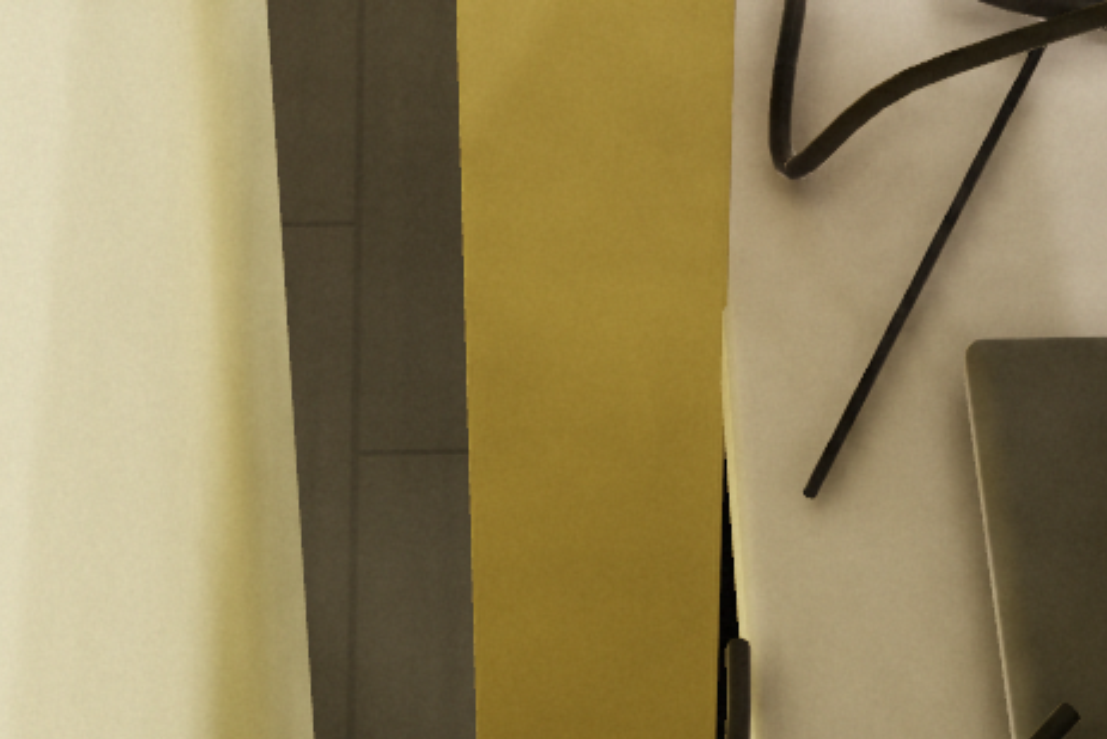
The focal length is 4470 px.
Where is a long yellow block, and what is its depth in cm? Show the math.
Pixel: (558, 718)
Opposite edges: (474, 573), (719, 573)
Size in the image = 719 − 474 = 245 px
Actual size ≈ 5.7 cm
Depth = focal length × actual size ÷ size in the image = 4470 × 5.7 ÷ 245 = 104.0 cm
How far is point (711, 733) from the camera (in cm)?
108.4
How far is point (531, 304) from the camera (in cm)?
98.5
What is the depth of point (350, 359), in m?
2.07
